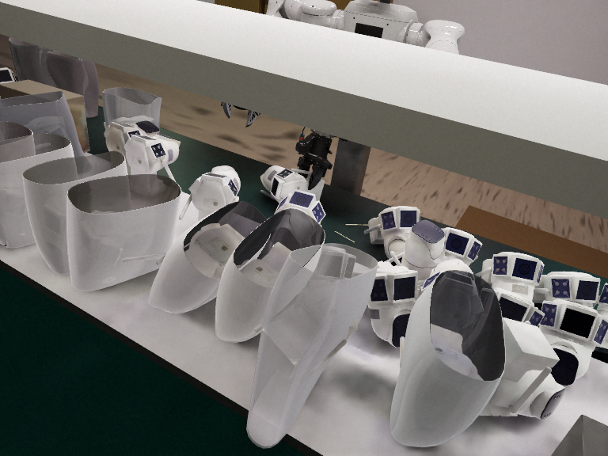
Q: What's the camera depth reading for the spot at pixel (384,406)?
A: 74.0 cm
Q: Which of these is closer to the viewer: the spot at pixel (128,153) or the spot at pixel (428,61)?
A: The spot at pixel (428,61)
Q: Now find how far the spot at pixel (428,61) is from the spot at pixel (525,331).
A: 45.7 cm
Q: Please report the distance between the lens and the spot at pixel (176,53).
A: 43.9 cm
